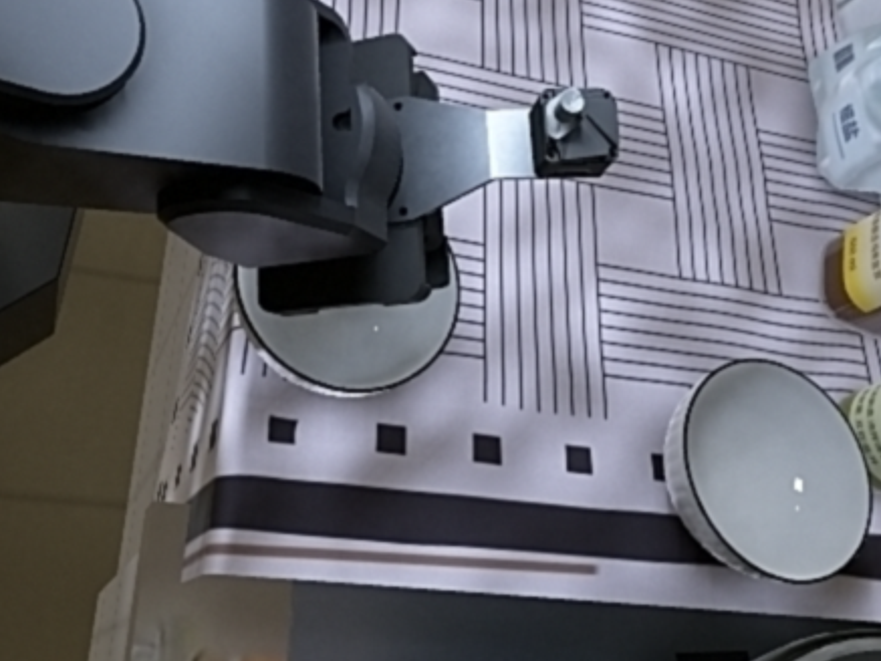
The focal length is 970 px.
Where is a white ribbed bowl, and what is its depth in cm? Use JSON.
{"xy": [757, 508], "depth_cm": 55.2}
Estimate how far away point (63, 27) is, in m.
0.231
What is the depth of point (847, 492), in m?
0.537
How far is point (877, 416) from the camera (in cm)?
56.1
